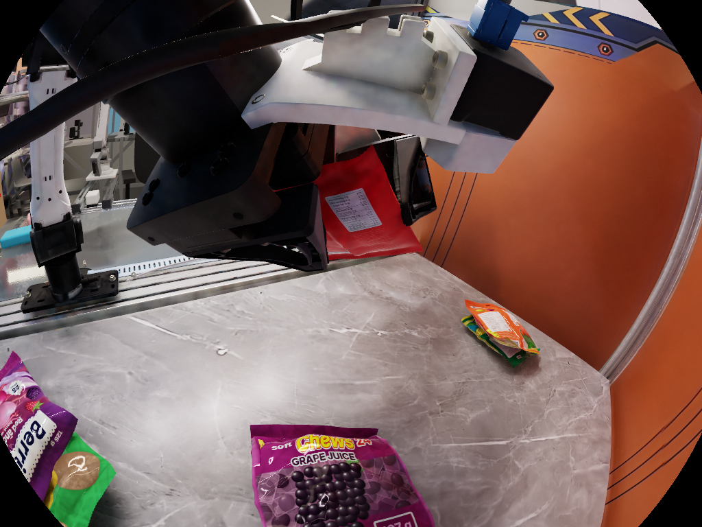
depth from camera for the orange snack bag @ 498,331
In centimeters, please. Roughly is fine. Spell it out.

forty-three centimetres

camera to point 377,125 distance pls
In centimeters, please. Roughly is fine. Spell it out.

seven centimetres

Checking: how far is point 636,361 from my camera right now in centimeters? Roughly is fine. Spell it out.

thirty-five centimetres

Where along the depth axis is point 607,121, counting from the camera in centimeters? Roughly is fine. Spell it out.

thirty-seven centimetres

